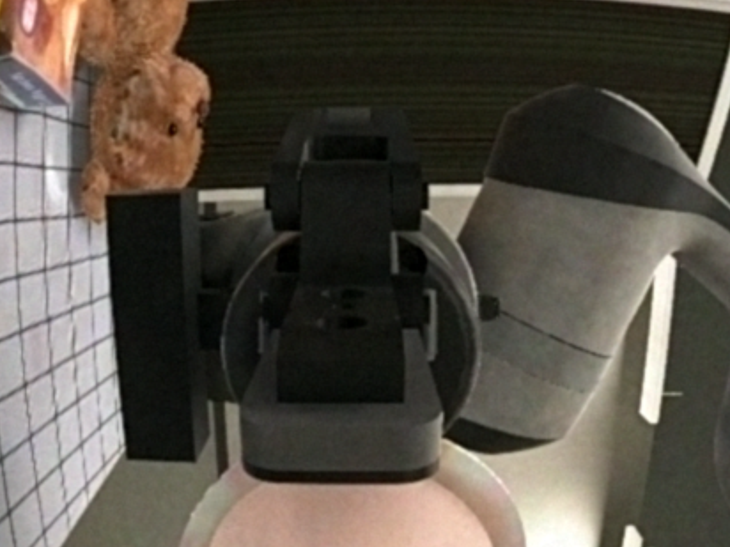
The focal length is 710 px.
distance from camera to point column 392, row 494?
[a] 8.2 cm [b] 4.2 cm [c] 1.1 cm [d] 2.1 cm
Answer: a
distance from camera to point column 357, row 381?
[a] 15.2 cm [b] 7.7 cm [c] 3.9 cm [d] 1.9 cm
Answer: b
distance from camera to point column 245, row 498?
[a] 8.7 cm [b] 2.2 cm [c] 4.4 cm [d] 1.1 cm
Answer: a
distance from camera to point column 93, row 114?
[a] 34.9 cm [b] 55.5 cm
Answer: b
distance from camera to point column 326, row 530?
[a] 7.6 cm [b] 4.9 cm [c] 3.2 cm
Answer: a
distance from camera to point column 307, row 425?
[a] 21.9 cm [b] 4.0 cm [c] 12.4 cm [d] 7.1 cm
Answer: d
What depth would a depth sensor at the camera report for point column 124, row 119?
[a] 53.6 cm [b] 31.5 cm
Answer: a
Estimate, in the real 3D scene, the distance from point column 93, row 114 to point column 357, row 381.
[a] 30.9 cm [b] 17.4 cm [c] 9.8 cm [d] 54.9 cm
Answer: d
